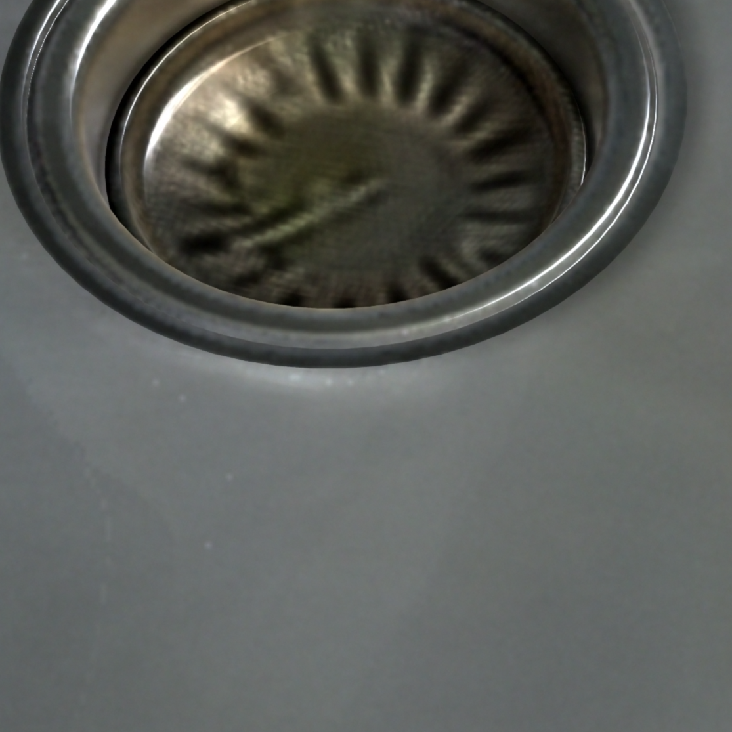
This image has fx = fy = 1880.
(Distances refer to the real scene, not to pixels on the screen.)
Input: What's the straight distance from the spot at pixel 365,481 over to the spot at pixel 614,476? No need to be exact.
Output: Looks like 0.04 meters.
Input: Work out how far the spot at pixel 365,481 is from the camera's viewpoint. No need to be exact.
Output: The spot at pixel 365,481 sits about 0.27 meters away.
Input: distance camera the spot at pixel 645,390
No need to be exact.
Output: Estimated at 0.28 meters.
